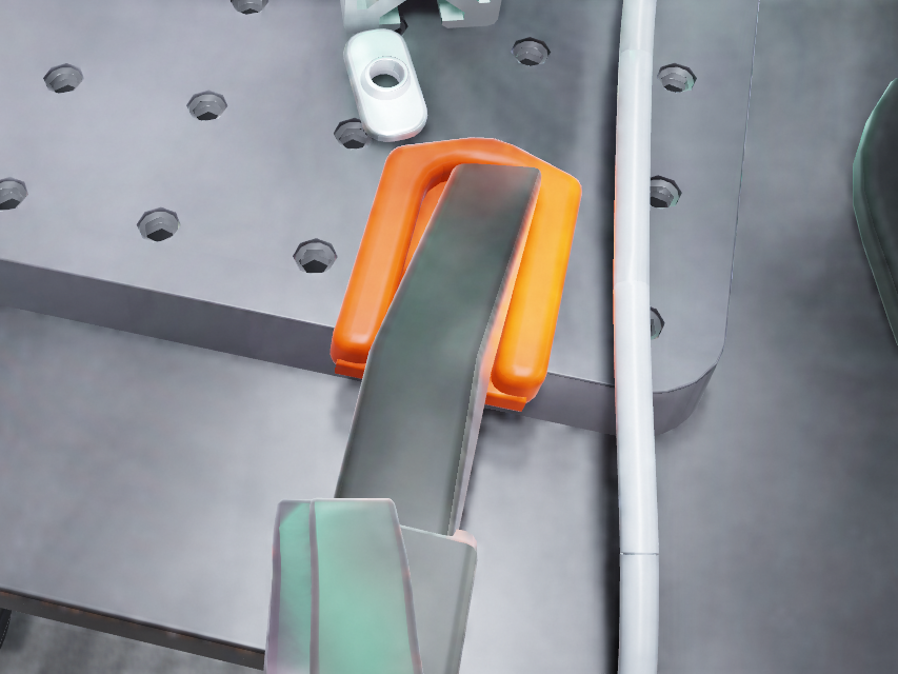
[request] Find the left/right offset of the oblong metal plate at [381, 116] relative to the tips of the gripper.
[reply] 1.9 cm right
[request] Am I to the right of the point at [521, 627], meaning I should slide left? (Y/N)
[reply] N
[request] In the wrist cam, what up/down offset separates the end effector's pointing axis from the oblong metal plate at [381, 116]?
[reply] 1.7 cm up
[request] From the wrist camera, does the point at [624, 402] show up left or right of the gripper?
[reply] right
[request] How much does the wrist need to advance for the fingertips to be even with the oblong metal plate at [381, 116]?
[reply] 13.3 cm
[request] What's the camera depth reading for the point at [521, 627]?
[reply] 16.9 cm
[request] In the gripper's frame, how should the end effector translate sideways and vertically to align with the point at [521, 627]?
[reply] 3.8 cm right, 4.9 cm down
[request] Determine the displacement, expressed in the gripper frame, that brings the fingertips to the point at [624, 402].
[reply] 5.1 cm right, 1.6 cm down, 8.6 cm forward
